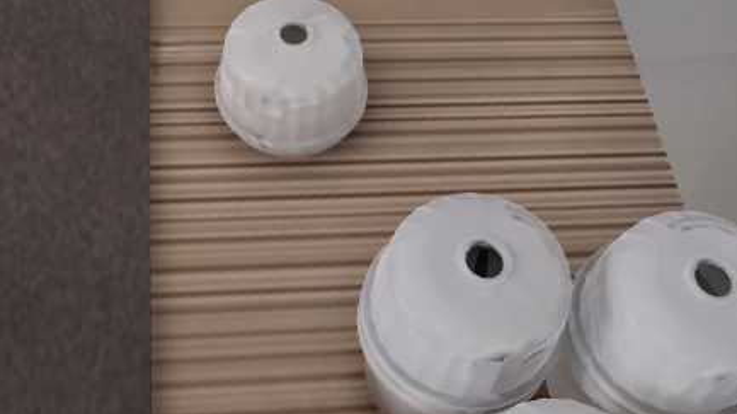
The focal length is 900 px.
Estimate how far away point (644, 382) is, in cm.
20.0
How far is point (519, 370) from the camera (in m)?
0.20
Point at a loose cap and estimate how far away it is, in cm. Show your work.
Location: (315, 60)
Endpoints: (216, 75), (365, 75)
Span in the image = 365 - 216 = 149 px
Actual span: about 4.8 cm
Depth = focal length * actual span / span in the image = 900 * 4.8 / 149 = 29.0 cm
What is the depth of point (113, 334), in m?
0.25
